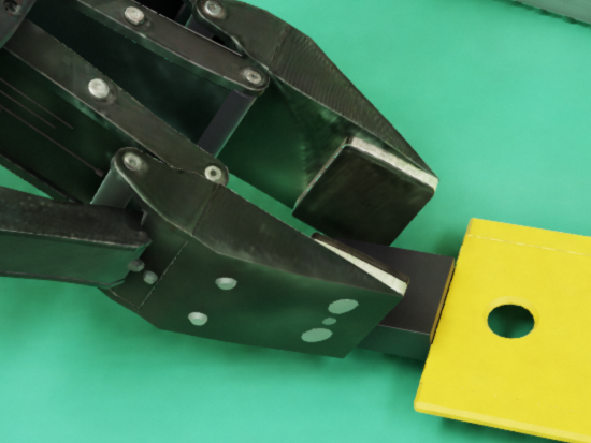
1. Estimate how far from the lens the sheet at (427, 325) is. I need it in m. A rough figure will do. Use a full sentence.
The camera is separated from the sheet at (427, 325) by 0.31 meters.
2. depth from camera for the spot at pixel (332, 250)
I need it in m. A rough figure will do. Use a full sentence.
From the lens, the spot at pixel (332, 250) is about 0.29 meters away.
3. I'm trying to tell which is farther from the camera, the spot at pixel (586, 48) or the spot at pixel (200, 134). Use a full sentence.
Comparing the spot at pixel (586, 48) with the spot at pixel (200, 134), the object at greater depth is the spot at pixel (586, 48).
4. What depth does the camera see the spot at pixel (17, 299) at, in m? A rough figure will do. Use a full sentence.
The range from the camera to the spot at pixel (17, 299) is 0.34 meters.
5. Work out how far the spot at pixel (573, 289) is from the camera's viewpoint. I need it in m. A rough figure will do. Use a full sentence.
The distance between the lens and the spot at pixel (573, 289) is 0.31 meters.
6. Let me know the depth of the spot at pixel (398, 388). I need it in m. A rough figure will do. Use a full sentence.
The depth at the spot at pixel (398, 388) is 0.32 meters.
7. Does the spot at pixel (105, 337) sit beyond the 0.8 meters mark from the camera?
No
